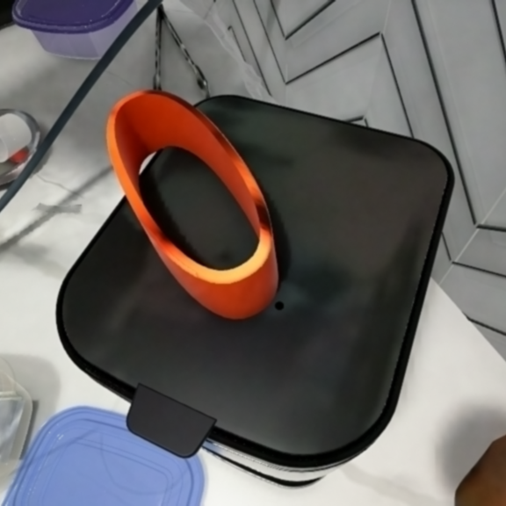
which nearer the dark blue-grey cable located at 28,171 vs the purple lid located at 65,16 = The dark blue-grey cable.
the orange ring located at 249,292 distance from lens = 5.8 inches.
